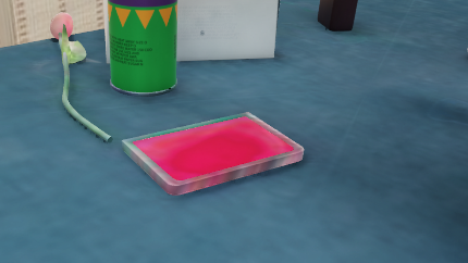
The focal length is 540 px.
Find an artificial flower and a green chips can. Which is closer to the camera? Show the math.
Artificial flower: at (69, 52), depth ≈ 64.7 cm
Green chips can: at (134, 74), depth ≈ 54.6 cm
Comparison: 54.6 < 64.7
Closer: green chips can
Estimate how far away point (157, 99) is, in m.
0.552
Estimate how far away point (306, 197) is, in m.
0.400
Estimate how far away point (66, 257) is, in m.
0.336
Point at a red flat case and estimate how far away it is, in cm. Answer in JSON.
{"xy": [179, 168], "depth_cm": 41.4}
